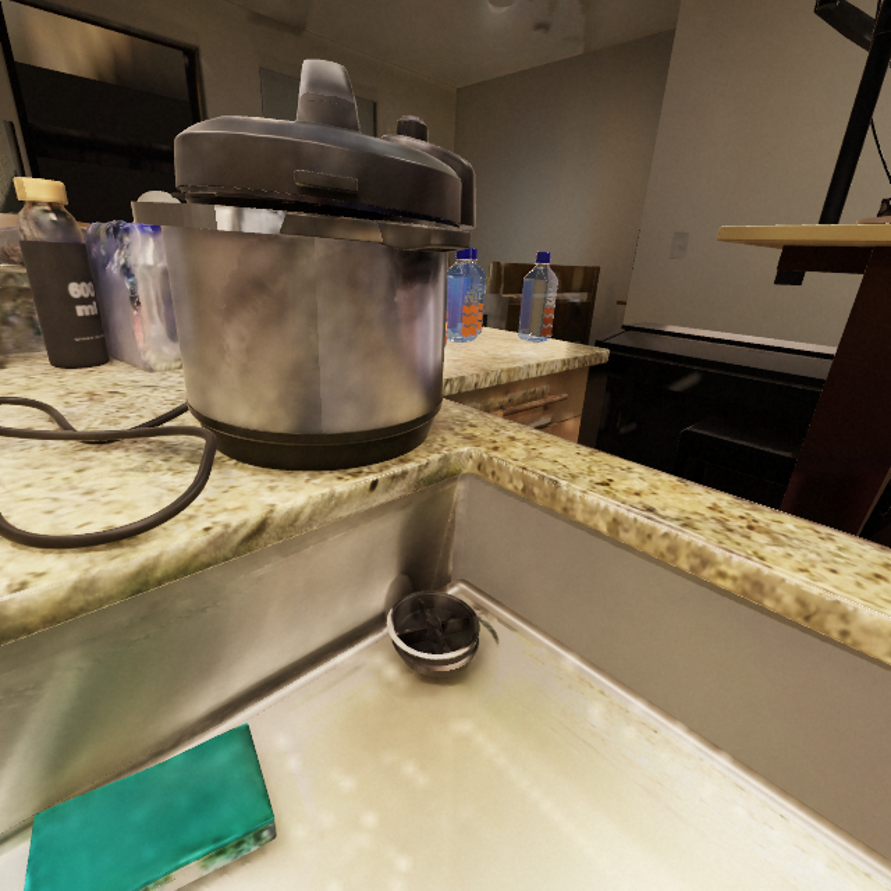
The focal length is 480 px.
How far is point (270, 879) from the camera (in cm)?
26.7
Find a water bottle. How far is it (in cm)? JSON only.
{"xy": [540, 327], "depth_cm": 103.7}
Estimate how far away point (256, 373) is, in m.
0.345
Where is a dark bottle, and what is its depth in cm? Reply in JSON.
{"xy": [49, 226], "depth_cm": 59.0}
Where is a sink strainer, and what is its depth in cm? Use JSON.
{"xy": [435, 620], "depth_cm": 41.5}
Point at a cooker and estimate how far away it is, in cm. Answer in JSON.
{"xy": [318, 166], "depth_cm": 30.2}
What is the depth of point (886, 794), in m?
0.274
